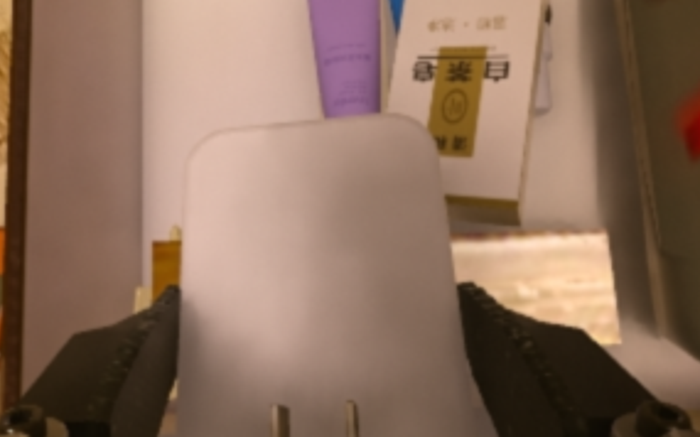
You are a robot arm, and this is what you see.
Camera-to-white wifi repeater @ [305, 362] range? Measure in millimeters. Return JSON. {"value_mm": 115}
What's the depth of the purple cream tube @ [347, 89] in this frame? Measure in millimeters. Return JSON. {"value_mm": 262}
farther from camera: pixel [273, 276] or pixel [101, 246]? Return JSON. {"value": "pixel [101, 246]"}
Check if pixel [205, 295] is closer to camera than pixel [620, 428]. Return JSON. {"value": false}
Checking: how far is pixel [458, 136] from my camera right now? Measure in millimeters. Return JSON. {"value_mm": 242}
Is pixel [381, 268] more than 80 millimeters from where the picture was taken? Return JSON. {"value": true}
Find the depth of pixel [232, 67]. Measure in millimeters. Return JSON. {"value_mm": 310}
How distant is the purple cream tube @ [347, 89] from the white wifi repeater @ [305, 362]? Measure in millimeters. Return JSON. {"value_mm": 170}
